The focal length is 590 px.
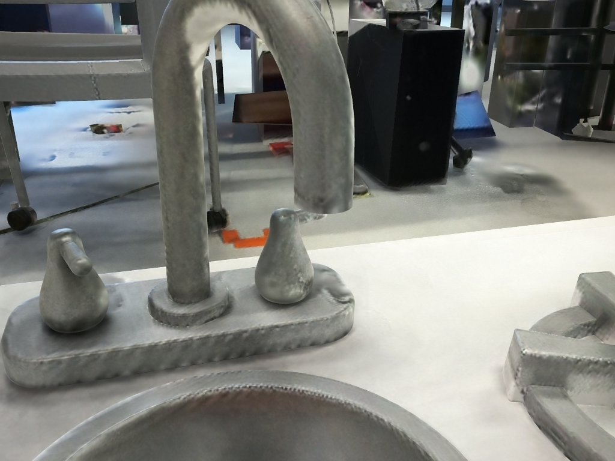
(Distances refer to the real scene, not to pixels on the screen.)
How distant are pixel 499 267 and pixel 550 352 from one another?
12.0 cm

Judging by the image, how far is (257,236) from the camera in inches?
56.32

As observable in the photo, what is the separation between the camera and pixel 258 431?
242 millimetres

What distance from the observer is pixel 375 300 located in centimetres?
30.8

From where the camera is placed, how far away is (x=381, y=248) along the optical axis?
365mm

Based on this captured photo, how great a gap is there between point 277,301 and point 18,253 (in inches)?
48.50

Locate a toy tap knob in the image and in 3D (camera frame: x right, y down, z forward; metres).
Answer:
(73, 297), at (-0.098, 0.028, 0.244)

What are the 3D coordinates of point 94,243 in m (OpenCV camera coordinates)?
(-0.502, 0.030, 1.381)

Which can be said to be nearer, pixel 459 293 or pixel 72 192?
pixel 459 293

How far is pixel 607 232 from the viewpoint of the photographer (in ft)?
1.29

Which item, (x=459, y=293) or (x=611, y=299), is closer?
(x=611, y=299)

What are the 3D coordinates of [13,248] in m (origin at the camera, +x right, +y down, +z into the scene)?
(-0.679, 0.041, 1.351)

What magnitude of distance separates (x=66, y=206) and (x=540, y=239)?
1453 millimetres

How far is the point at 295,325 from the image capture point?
261mm

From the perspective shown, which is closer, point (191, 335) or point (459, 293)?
point (191, 335)

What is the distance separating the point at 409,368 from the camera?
256mm

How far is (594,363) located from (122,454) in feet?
0.60

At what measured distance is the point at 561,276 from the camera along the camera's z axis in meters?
0.34
